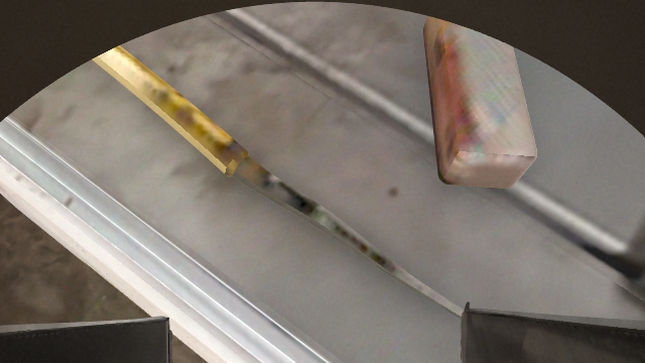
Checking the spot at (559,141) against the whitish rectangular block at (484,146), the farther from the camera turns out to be the spot at (559,141).
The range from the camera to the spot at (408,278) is 17.9 cm.
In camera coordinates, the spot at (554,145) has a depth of 22.2 cm.
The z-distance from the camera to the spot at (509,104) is 19.5 cm.
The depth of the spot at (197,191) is 19.7 cm.
